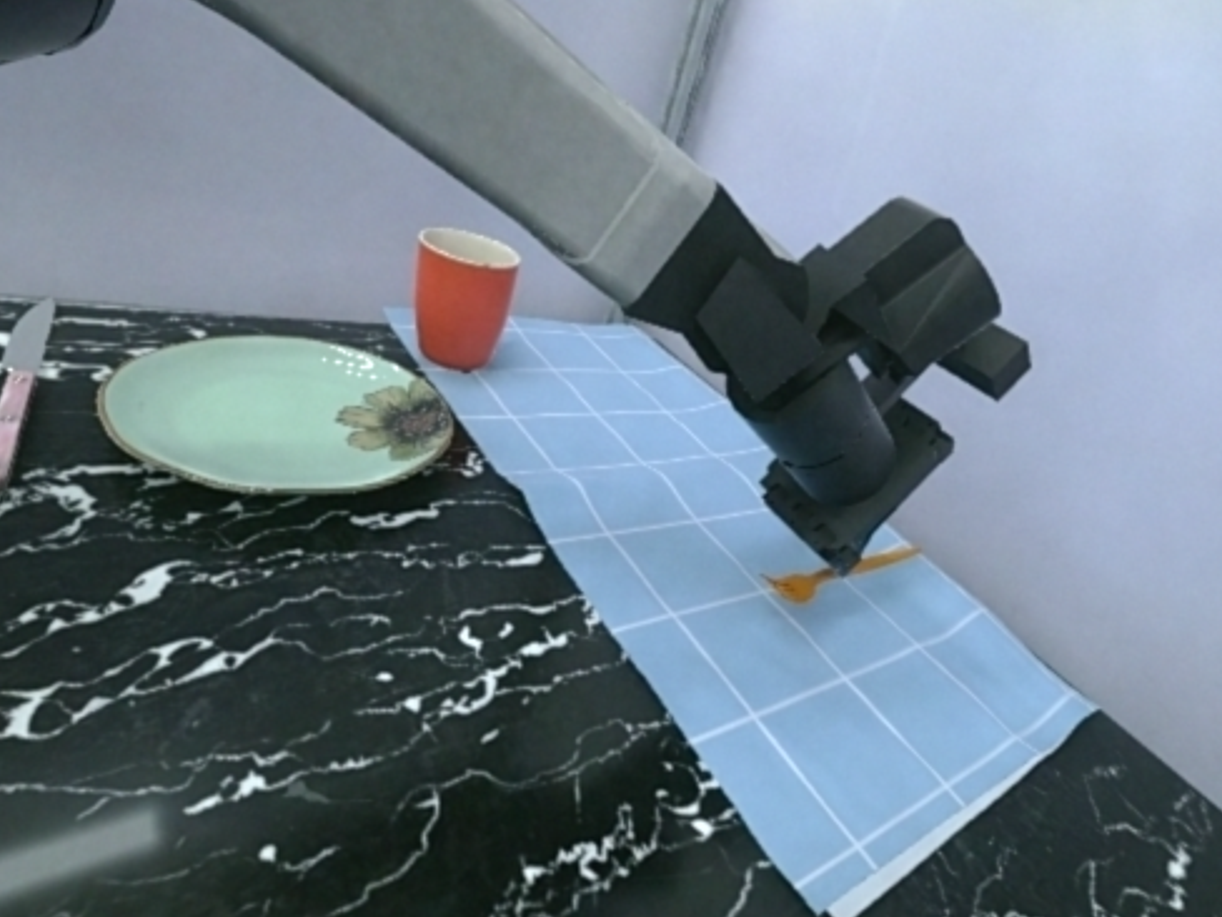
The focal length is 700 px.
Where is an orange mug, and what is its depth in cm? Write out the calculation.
Pixel: (474, 306)
Edges: (445, 368), (473, 233)
Span in pixels = sqrt((473 - 445)**2 + (368 - 233)**2) = 138 px
Physical span ~ 12.4 cm
Distance = focal length * physical span / span in pixels = 700 * 12.4 / 138 = 62.9 cm
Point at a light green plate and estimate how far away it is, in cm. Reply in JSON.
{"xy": [261, 397], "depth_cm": 48.0}
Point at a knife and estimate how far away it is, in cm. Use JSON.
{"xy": [3, 429], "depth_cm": 37.8}
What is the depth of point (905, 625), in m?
0.511
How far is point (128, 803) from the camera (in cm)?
25.7
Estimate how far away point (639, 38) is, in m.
0.711
